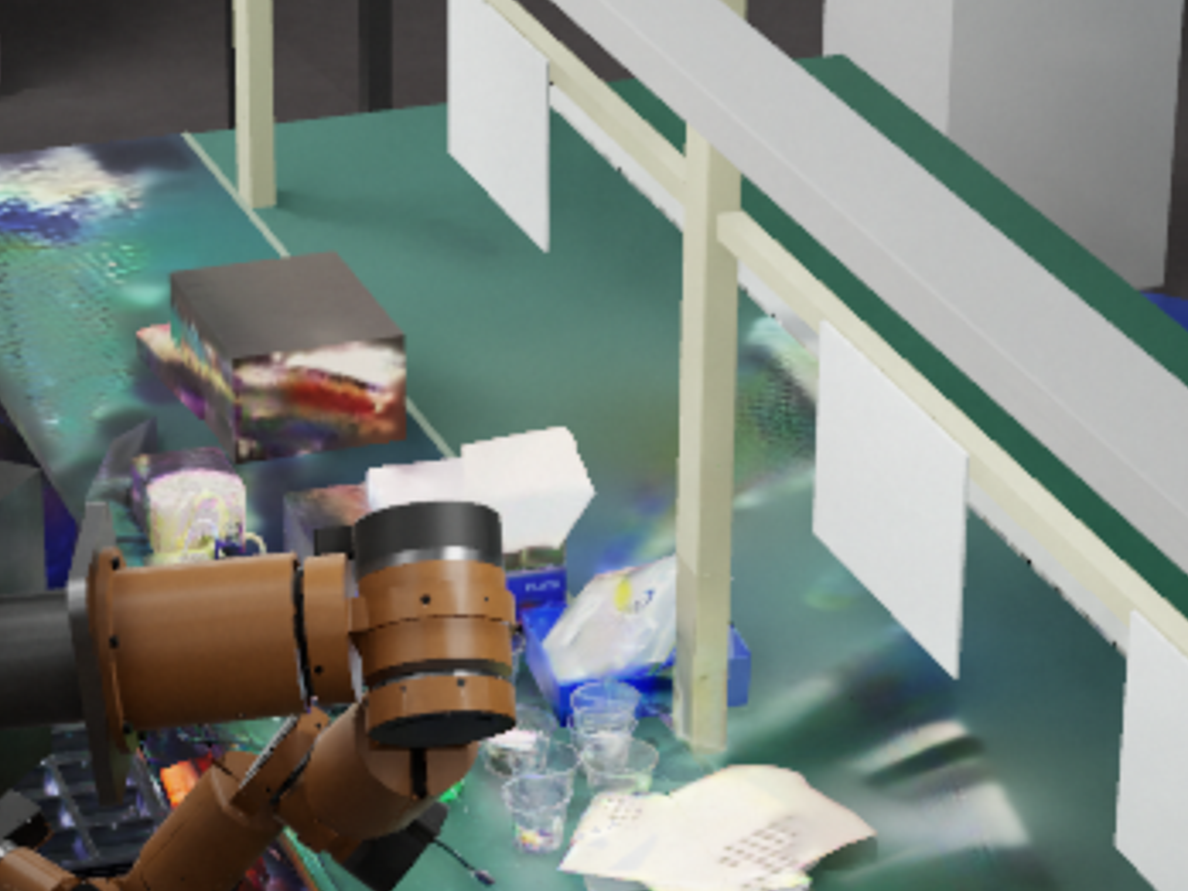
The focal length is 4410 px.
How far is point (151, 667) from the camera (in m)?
3.52
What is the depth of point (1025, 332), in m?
2.90
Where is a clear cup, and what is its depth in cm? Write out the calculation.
Pixel: (544, 759)
Endpoints: (509, 752), (576, 768)
Span in the image = √((576 - 509)² + (768 - 752)²) = 69 px
Actual span ≈ 6.7 cm
Depth = focal length × actual span / span in the image = 4410 × 6.7 / 69 = 428.2 cm
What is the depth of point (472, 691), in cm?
351.6
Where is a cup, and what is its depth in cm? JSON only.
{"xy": [612, 701], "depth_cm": 433.7}
